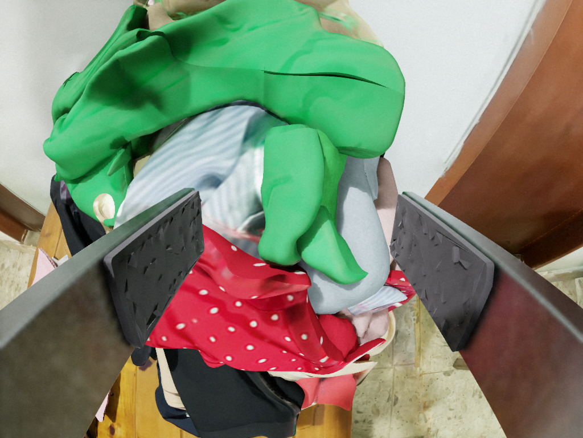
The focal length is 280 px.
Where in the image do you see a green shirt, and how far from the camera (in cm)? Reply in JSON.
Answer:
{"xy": [101, 129], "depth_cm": 15.0}

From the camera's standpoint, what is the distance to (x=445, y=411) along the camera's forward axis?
0.962m

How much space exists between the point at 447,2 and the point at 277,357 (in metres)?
0.357

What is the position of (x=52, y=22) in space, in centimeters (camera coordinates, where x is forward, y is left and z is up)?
(17.9, 28.4, 23.3)

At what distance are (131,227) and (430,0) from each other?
0.994ft

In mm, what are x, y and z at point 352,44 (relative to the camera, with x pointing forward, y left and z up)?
(155, -41, 116)

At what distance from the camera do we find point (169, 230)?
0.218 ft

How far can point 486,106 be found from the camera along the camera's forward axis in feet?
0.975

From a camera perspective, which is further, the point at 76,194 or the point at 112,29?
the point at 112,29

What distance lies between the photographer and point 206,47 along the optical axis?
0.151 m

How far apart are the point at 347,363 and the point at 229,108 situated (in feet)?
0.721

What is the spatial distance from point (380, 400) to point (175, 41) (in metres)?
1.363

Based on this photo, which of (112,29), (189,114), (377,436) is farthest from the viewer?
(377,436)

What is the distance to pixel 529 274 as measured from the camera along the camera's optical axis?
3.5 centimetres

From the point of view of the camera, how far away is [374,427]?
967 millimetres

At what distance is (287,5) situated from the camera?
0.149 metres

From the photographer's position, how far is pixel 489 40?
207 mm

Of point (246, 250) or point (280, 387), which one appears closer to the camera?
point (246, 250)
